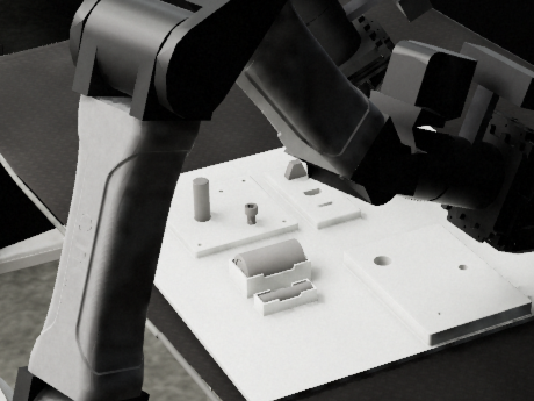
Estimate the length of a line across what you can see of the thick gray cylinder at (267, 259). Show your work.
Real size ≈ 6.0 cm
Edge pixels: (239, 268), (302, 250)
Apparent size = √((302 − 239)² + (268 − 250)²) = 66 px
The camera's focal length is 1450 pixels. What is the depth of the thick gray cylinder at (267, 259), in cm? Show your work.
Distance = focal length × real size / apparent size = 1450 × 6.0 / 66 = 131.8 cm
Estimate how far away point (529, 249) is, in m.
1.234
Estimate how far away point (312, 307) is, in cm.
129.4
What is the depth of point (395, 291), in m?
1.286
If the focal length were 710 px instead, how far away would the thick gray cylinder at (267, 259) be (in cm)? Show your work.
Distance = focal length × real size / apparent size = 710 × 6.0 / 66 = 64.5 cm
